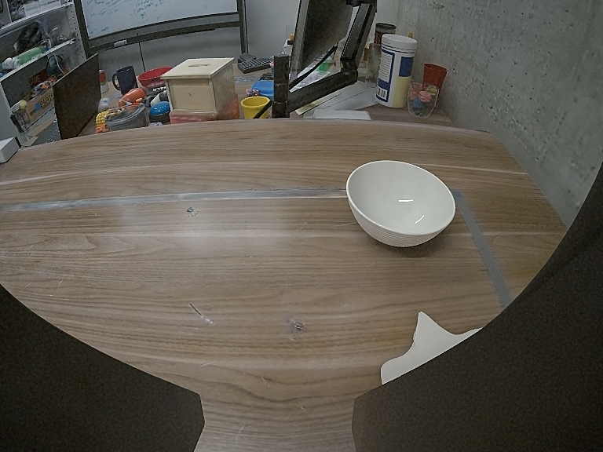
the spot at [451, 237] depth value (m):
0.403
range to the dark rectangular panel at [82, 100] (m):
0.804
closer one (the wipes canister at [395, 80], the white bowl at [406, 202]):
white bowl
the wooden box at [207, 74] distance from viewpoint (m):
0.612
the spot at [173, 126]–the keyboard at [246, 67] distance (m):
0.657
the spot at [338, 136] minus the spot at [417, 302] depth (m):
0.257
closest to lens, the spot at [173, 126] or the keyboard at [246, 67]:
spot at [173, 126]
